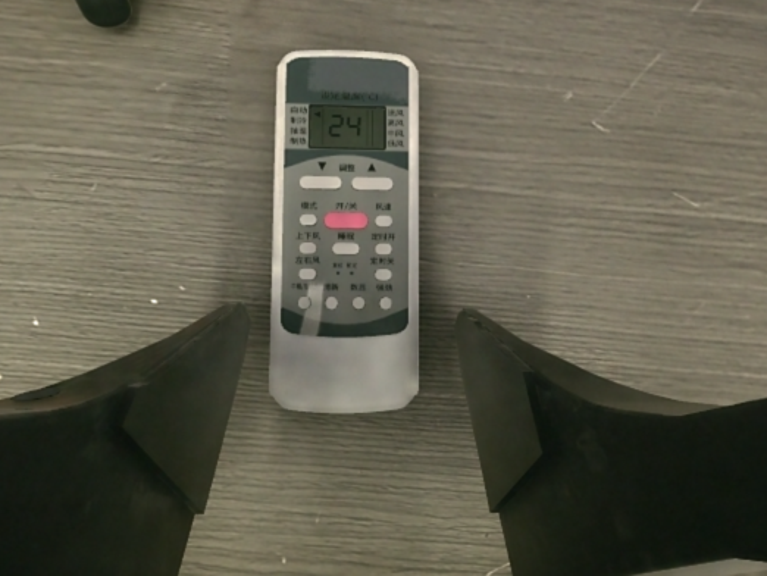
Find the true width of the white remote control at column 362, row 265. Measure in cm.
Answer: Approx. 5 cm.
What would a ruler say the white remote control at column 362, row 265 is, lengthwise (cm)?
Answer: Approx. 13 cm.
